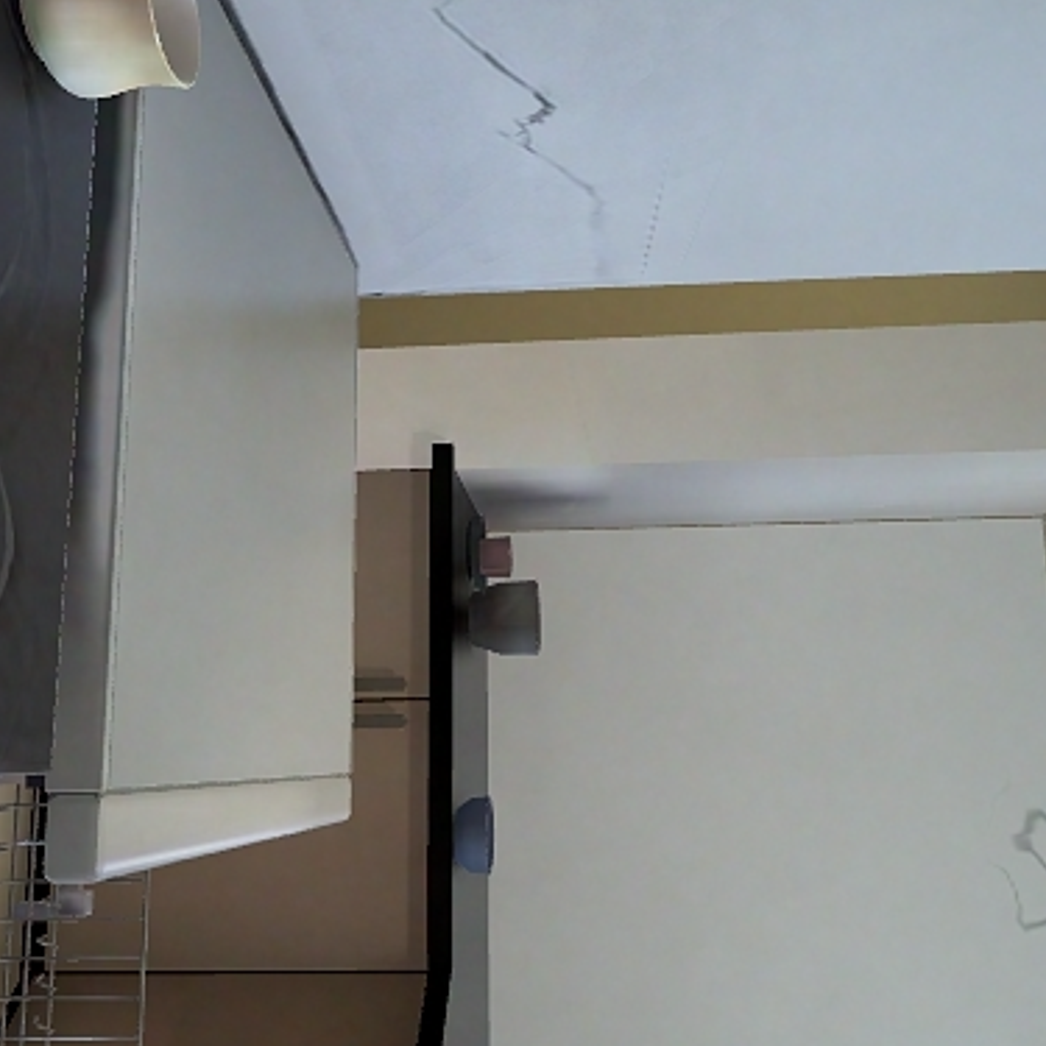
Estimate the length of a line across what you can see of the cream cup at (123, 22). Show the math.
True span ≈ 8.5 cm
Edges: (23, 22), (197, 22)
Span in the image = 197 − 23 = 174 px
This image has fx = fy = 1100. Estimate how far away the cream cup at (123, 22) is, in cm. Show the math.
Distance = focal length × true span / span in the image = 1100 × 8.5 / 174 = 53.7 cm
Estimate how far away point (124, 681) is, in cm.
61.1
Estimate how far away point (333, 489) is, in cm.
110.2
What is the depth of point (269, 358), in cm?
89.8
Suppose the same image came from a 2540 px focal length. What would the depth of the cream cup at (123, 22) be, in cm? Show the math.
Distance = focal length × true span / span in the image = 2540 × 8.5 / 174 = 124.1 cm
